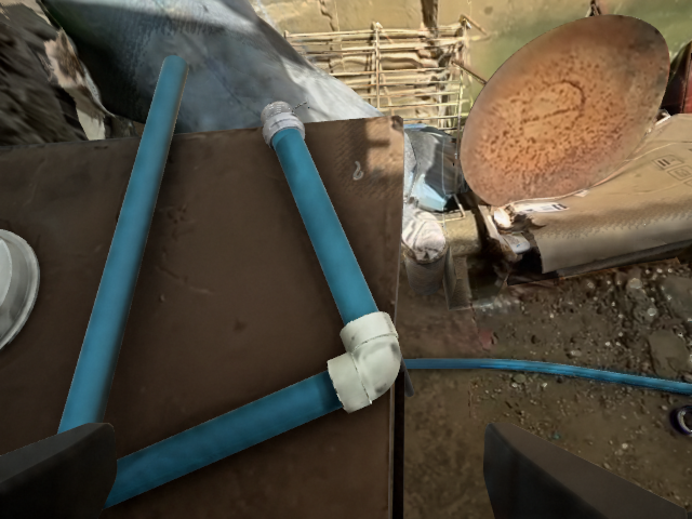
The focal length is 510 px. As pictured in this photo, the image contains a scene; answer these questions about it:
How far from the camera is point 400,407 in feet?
2.83

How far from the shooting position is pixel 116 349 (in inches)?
11.68

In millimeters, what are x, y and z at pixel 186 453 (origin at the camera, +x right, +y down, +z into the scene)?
(-83, 102, 269)

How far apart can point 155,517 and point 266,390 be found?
0.292 ft

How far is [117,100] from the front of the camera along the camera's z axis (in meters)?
0.67

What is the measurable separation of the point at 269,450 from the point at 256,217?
15.3 centimetres

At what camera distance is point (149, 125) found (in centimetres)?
37.8

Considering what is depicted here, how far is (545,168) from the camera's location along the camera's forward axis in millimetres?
1025

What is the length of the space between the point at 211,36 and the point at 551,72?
1.897 feet

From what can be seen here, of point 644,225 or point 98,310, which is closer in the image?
point 98,310

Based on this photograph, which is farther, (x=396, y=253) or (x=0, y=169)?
(x=0, y=169)

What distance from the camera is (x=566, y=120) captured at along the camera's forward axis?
0.97m

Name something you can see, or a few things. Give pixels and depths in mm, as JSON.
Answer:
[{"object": "tan rack", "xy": [377, 58], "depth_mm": 971}, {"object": "rusty round metal disc", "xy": [572, 68], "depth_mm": 890}, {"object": "long blue pipe", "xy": [101, 344], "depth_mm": 291}]

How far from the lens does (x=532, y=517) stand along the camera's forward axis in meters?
0.07

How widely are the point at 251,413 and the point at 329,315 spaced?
76mm

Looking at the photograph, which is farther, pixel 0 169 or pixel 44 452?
pixel 0 169

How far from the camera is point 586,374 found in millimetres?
1080

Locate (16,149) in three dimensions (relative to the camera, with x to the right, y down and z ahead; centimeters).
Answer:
(-26.8, -9.0, 41.9)
